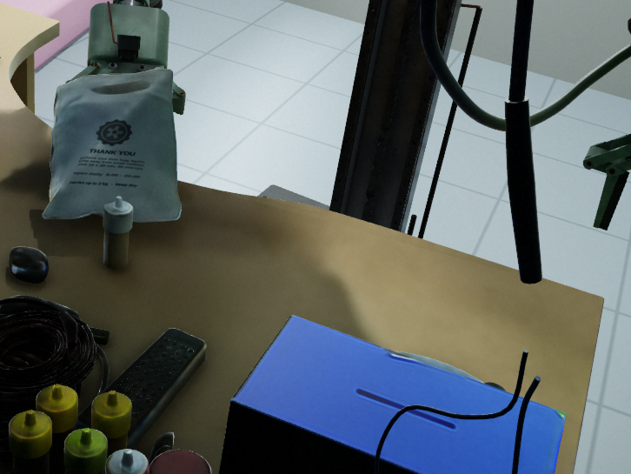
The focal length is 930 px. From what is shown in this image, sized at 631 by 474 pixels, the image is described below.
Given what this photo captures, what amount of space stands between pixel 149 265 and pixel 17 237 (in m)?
0.147

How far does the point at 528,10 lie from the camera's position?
11.72 inches

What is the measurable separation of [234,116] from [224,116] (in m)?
0.034

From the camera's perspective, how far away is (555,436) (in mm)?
556

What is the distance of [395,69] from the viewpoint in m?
1.541

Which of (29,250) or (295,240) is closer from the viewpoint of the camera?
(29,250)

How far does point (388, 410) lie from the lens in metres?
0.551

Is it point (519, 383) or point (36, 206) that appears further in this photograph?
point (36, 206)

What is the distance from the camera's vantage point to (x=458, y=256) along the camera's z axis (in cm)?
111.4

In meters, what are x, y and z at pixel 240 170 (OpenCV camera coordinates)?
(-0.221, -0.195, 2.751)

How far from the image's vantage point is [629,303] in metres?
2.477

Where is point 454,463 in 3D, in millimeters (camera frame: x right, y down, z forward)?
(78, 127, 524)

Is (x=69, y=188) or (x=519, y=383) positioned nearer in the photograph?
(x=519, y=383)

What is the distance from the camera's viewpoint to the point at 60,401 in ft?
2.329

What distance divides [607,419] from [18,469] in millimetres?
1638

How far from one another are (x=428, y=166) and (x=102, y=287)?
6.900 ft

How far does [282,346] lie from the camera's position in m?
0.586
